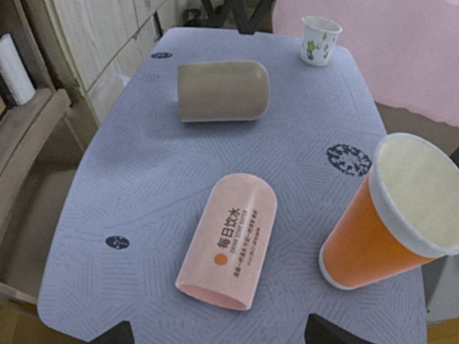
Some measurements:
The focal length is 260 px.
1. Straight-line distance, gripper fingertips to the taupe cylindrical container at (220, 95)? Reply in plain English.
It's 25 centimeters.
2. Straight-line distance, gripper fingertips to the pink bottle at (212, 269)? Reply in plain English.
It's 7 centimeters.
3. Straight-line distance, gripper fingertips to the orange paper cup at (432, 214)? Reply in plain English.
It's 18 centimeters.
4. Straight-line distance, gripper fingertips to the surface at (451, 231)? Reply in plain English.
It's 16 centimeters.
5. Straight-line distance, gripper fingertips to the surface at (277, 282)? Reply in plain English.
It's 14 centimeters.
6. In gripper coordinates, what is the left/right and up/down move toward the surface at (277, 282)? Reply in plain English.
It's 5 centimeters right and 5 centimeters down.
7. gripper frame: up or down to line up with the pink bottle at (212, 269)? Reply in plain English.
It's down in the gripper's frame.
